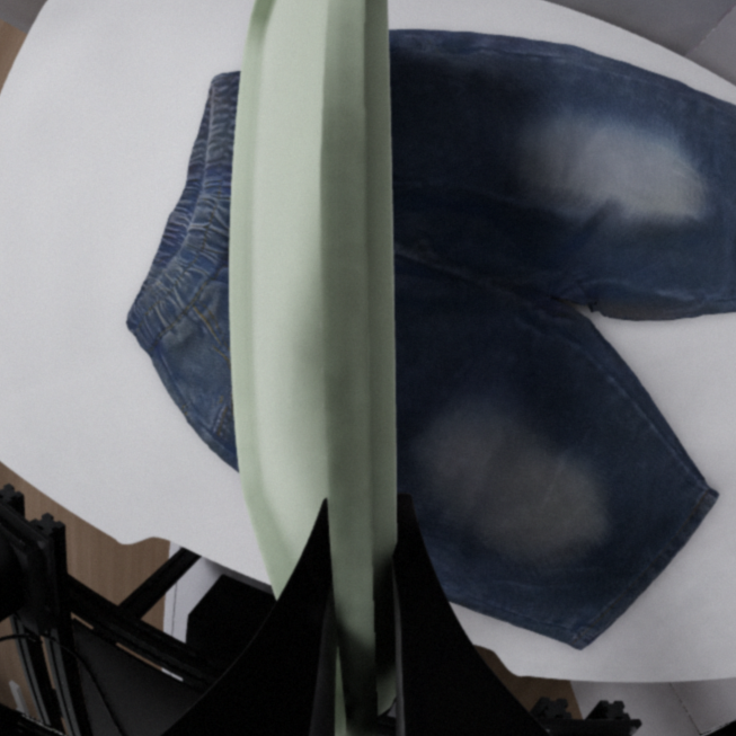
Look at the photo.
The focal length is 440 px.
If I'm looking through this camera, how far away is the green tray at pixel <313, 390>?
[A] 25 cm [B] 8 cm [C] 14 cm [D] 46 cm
[C]
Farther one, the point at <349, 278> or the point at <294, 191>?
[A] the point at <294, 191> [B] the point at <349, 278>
[A]
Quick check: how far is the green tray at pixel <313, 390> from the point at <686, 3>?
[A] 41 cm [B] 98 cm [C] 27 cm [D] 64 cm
[A]
